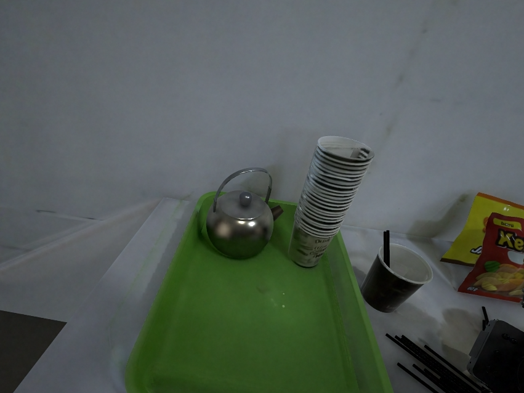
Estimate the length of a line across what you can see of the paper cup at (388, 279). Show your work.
Physical size ≈ 10.7 cm
Edges: (366, 302), (416, 252)
Apparent size = √((416 − 366)² + (302 − 252)²) = 71 px
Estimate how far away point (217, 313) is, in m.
0.337
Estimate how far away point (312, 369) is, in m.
0.293
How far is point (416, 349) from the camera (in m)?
0.322
